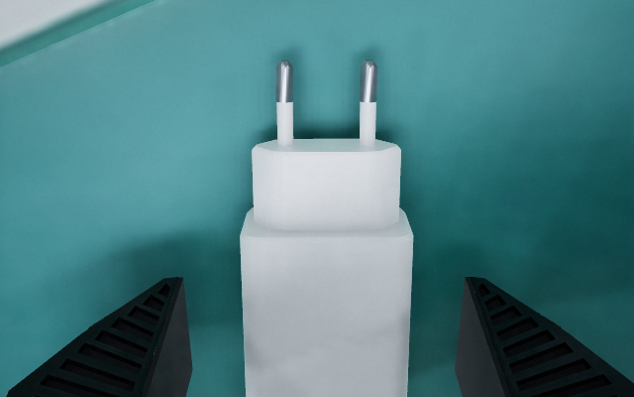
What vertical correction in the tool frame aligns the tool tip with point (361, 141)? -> 4 centimeters up
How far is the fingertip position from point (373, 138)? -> 4 centimeters
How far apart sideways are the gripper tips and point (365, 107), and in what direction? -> 1 centimeter right
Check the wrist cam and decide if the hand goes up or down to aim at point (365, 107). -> Up
